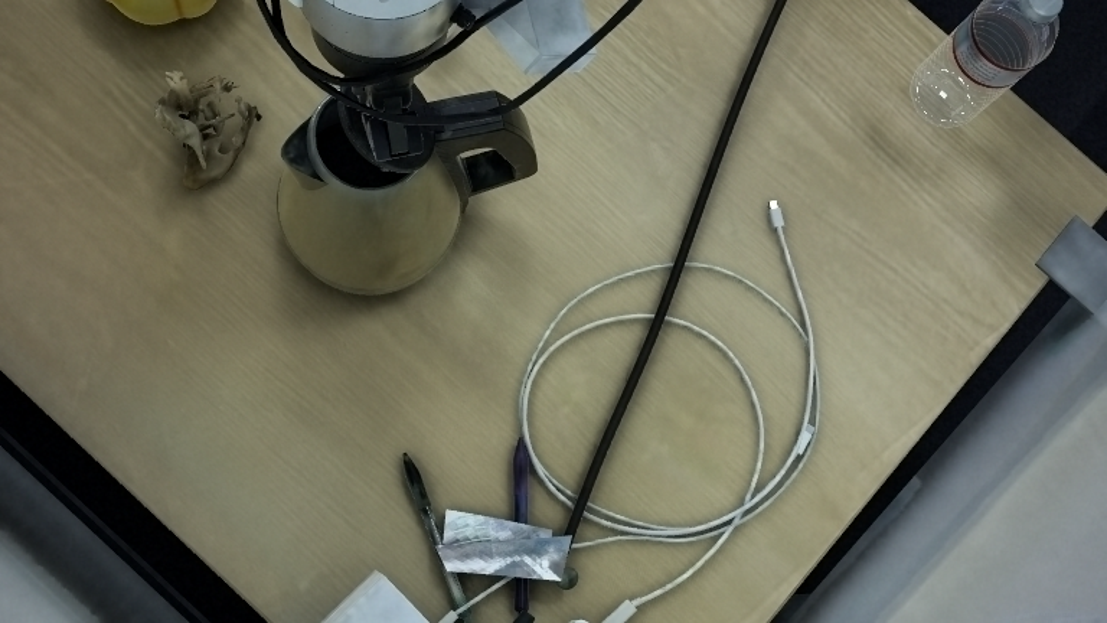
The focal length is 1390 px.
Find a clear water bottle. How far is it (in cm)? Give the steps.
Pixel: (963, 64)
Opposite edges: (954, 30), (1010, 86)
Size in pixels = √((1010 − 954)² + (86 − 30)²) = 79 px
Physical size ≈ 6.2 cm
Distance = focal length × physical size / size in pixels = 1390 × 6.2 / 79 = 109.1 cm
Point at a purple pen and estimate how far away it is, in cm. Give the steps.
Pixel: (519, 514)
Opposite edges: (521, 437), (521, 523)
Size in pixels = 523 − 437 = 86 px
Physical size ≈ 6.6 cm
Distance = focal length × physical size / size in pixels = 1390 × 6.6 / 86 = 106.7 cm
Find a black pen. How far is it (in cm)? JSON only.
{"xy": [414, 482], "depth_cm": 104.8}
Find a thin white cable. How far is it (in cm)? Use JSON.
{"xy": [810, 434], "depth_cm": 109.8}
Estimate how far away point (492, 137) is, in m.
0.946
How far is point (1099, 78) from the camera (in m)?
2.148
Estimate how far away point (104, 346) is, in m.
1.052
